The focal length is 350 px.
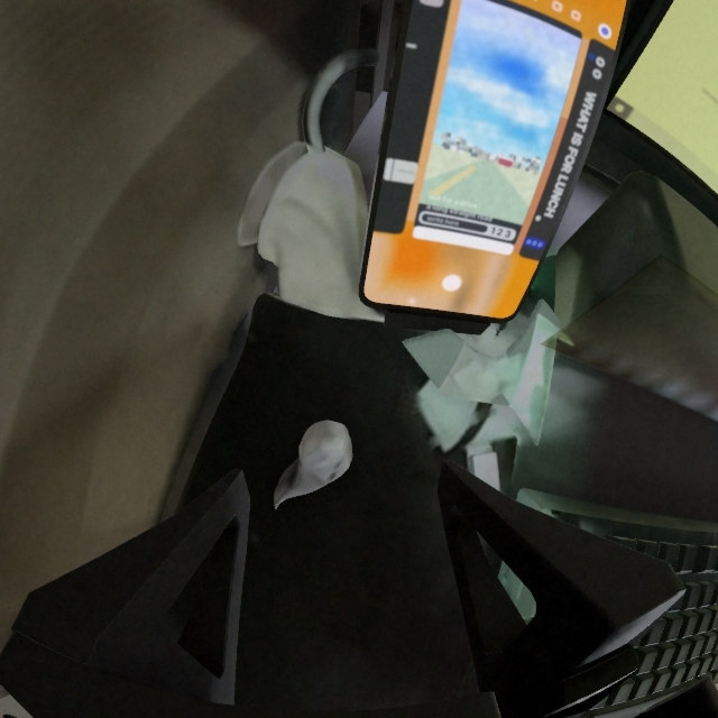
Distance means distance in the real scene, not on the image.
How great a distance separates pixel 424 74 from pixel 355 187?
79 mm

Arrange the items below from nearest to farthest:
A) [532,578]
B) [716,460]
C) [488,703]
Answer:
[488,703]
[532,578]
[716,460]

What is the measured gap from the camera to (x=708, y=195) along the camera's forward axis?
0.363 ft

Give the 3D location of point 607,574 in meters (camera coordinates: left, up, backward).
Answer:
(-0.039, -0.034, -0.038)

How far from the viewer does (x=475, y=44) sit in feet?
0.25

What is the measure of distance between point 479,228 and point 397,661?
0.20 meters

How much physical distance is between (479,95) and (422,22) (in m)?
0.03

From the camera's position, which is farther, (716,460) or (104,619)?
(716,460)

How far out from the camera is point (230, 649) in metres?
0.07

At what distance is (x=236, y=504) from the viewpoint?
0.297 ft

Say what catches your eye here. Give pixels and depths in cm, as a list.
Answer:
- pale green paper (478, 371): 16.0 cm
- phone (489, 163): 10.8 cm
- crumpled white paper (329, 459): 12.6 cm

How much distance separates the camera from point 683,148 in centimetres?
9.9

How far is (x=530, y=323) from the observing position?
158 mm

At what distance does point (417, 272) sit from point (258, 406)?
93 mm

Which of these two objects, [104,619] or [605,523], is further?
[605,523]

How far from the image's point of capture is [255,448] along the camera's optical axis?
5.91 inches

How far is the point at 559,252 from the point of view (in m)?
0.17

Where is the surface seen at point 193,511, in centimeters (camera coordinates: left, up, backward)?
(3.8, -3.5, -7.0)
